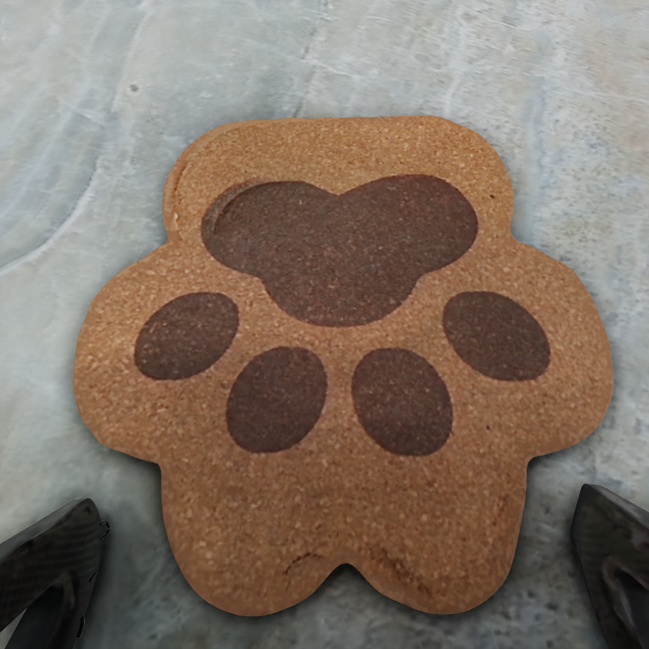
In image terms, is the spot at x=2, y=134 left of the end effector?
Yes.

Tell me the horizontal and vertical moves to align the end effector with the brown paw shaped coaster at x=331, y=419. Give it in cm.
Left 0.0 cm; up 1.4 cm.

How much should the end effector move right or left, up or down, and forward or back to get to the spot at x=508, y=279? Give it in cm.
Right 4.2 cm; up 3.7 cm; forward 3.6 cm.

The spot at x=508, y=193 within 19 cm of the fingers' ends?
Yes.

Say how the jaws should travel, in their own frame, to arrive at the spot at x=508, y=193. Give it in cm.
Right 4.5 cm; up 5.4 cm; forward 5.4 cm.

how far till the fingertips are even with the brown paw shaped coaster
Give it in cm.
1.2 cm.

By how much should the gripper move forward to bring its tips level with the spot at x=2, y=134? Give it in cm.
8.3 cm.

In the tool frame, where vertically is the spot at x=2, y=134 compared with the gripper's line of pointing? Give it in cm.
Up 6.7 cm.

